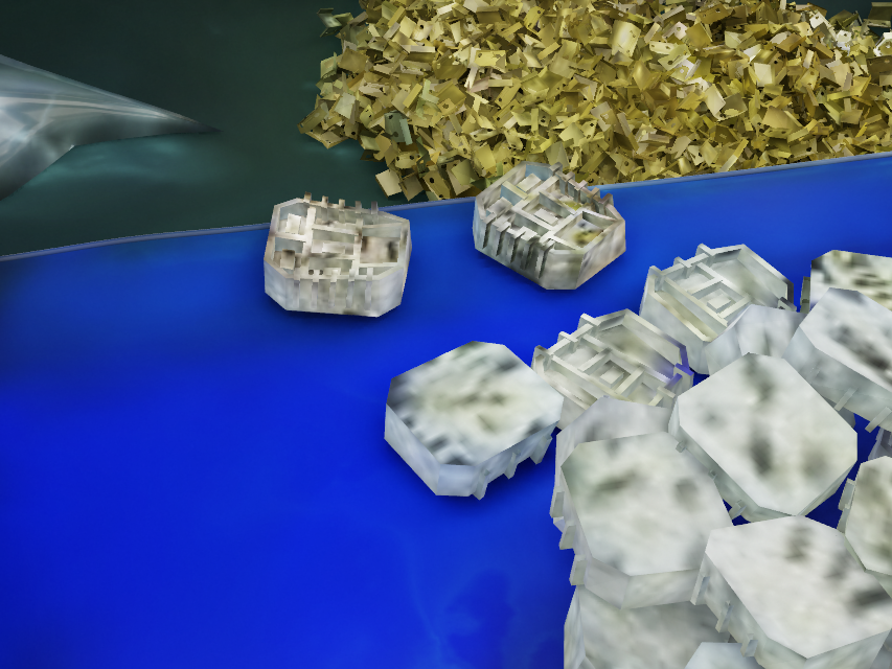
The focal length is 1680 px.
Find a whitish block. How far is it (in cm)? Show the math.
Position in the image: (549, 209)
Opposite edges: (487, 187), (612, 260)
Size in pixels = √((612 - 487)² + (260 - 187)²) = 145 px
True size ≈ 5.0 cm
Depth = focal length × true size / size in pixels = 1680 × 5.0 / 145 = 57.9 cm
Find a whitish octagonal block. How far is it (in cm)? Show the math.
Position in the image: (431, 410)
Opposite edges: (413, 469), (526, 364)
Size in pixels = √((526 - 413)² + (469 - 364)²) = 154 px
True size ≈ 4.9 cm
Depth = focal length × true size / size in pixels = 1680 × 4.9 / 154 = 53.5 cm
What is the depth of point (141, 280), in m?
0.554
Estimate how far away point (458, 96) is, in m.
0.646
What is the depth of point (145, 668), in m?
0.446
